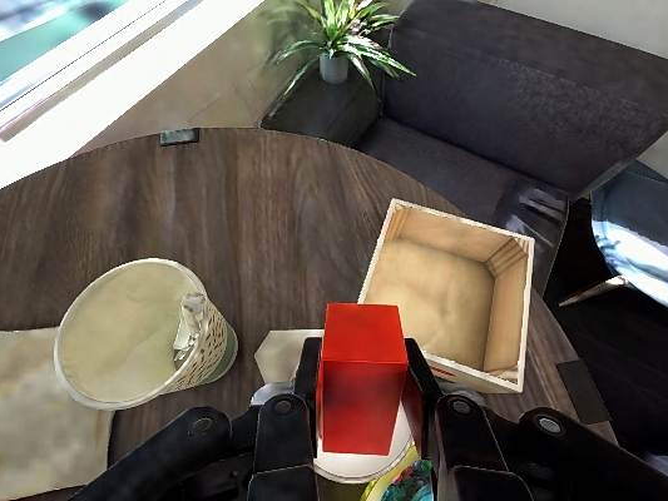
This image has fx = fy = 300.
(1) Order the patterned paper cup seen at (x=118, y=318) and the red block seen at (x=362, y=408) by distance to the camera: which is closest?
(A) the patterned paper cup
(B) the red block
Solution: (B) the red block
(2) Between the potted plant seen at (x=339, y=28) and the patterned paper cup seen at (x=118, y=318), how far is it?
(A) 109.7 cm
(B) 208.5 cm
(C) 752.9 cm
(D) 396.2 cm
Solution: (A) 109.7 cm
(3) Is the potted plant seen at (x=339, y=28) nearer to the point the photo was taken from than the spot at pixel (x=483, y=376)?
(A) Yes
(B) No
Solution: (B) No
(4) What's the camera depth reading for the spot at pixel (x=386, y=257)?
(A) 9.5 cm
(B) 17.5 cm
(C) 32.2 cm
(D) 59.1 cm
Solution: (C) 32.2 cm
